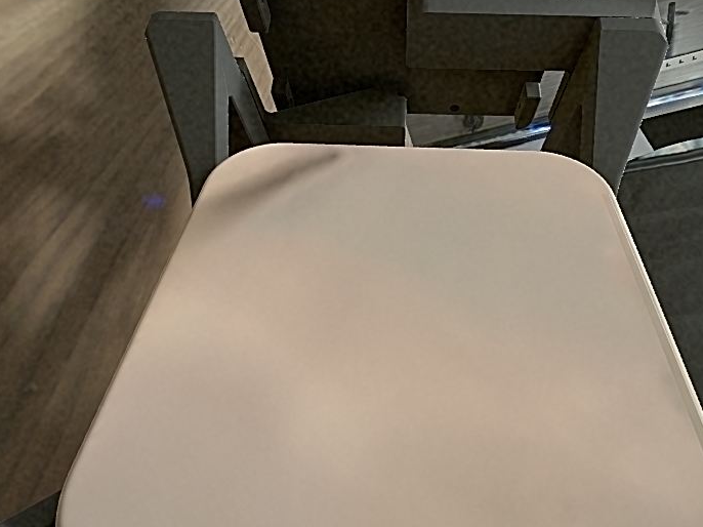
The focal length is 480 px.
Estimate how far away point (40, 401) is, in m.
0.15
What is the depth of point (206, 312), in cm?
8.6
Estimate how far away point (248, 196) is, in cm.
10.8
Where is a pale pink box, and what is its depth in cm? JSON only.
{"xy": [428, 460], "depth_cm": 7.0}
